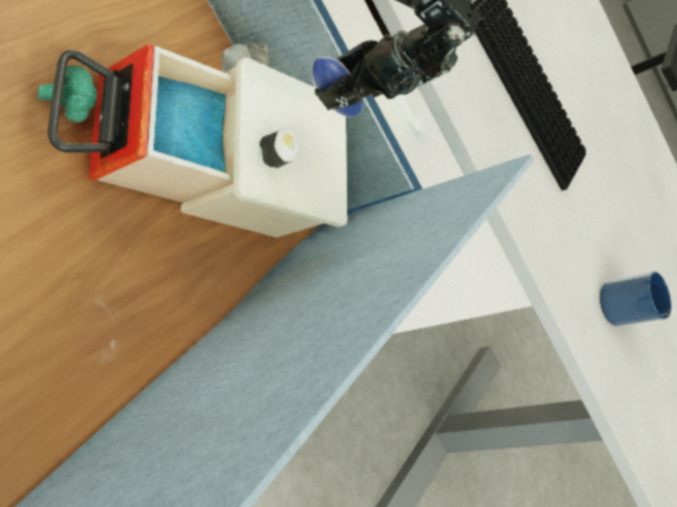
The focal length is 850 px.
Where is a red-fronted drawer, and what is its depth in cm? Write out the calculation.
Pixel: (149, 173)
Edges: (135, 189), (155, 46)
Size in the image = √((155 − 135)² + (189 − 46)²) = 144 px
Actual size ≈ 14.6 cm
Distance from the camera = focal length × actual size / size in the image = 850 × 14.6 / 144 = 86.2 cm
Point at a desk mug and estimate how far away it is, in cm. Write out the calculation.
Pixel: (627, 302)
Edges: (601, 305), (669, 293)
Size in the image = √((669 − 601)² + (305 − 293)²) = 69 px
Actual size ≈ 12.2 cm
Distance from the camera = focal length × actual size / size in the image = 850 × 12.2 / 69 = 150.3 cm
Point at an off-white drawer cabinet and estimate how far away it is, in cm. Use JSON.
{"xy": [265, 190], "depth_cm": 84.8}
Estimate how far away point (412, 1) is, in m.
0.771
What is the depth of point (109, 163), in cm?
79.9
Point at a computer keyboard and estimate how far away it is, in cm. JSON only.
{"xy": [498, 30], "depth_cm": 143.5}
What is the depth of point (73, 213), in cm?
79.8
